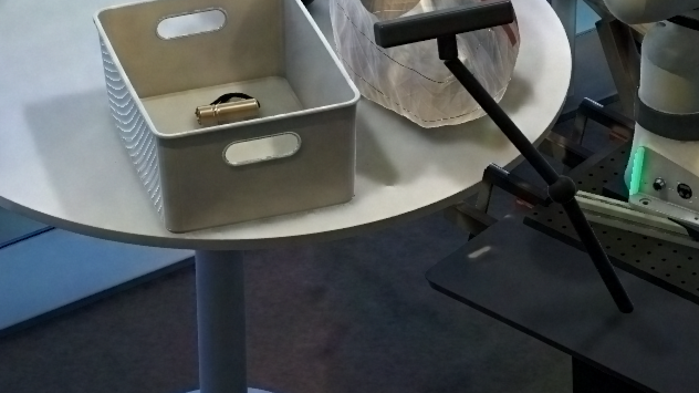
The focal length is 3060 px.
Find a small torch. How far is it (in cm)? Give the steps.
Location: (252, 109)
Edges: (194, 112), (257, 101)
Size in the image = √((257 - 194)² + (112 - 101)²) = 64 px
Physical size ≈ 9.3 cm
Depth = focal length × physical size / size in the image = 3060 × 9.3 / 64 = 444.7 cm
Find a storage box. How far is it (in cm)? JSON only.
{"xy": [273, 150], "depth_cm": 437.3}
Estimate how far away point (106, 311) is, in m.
5.32
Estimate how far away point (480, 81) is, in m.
4.33
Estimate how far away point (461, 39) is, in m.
4.30
